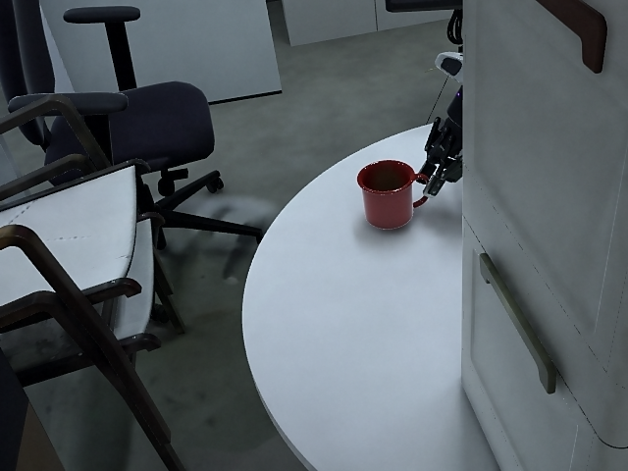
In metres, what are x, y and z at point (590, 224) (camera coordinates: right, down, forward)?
(0.173, -0.007, 0.433)

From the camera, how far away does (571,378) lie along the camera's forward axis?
0.511 meters

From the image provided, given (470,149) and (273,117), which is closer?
(470,149)

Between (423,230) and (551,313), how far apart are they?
0.589 meters

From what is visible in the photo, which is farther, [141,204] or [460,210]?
[141,204]

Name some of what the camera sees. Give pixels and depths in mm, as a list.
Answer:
- red mug (389,198): 1072 mm
- chair (92,218): 1583 mm

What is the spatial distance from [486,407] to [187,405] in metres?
1.219

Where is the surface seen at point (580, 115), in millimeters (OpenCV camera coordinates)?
(160, -72, 415)

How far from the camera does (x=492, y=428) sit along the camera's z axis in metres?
0.766

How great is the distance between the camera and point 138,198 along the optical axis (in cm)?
219.8

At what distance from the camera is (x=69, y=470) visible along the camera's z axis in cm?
173.4

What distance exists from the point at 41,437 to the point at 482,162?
3.118 feet

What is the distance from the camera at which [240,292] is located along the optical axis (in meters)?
2.154

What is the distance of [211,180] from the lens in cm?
250.8

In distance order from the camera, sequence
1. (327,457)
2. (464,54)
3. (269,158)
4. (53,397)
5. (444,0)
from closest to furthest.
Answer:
(464,54) → (327,457) → (444,0) → (53,397) → (269,158)

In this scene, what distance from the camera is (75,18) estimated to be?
6.834 ft

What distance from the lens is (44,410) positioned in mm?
1895

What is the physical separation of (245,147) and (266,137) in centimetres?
10.1
